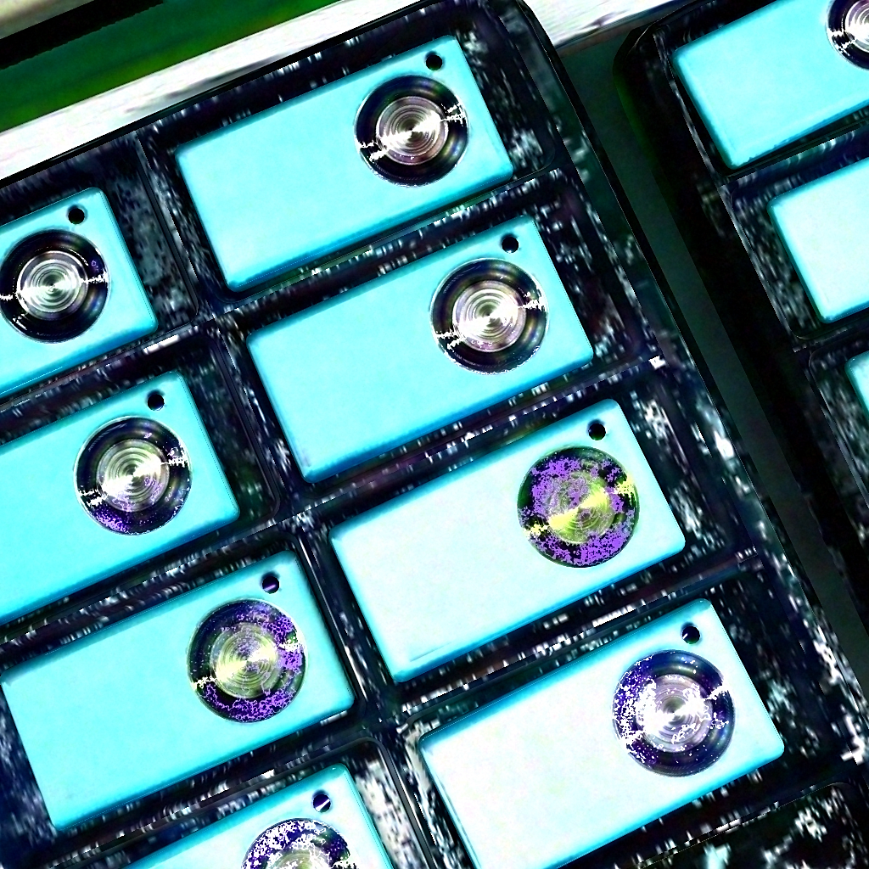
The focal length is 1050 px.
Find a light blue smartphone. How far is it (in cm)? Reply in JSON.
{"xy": [79, 503], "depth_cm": 34.6}
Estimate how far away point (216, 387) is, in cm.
35.6
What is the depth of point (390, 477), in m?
0.34
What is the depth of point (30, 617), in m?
0.35
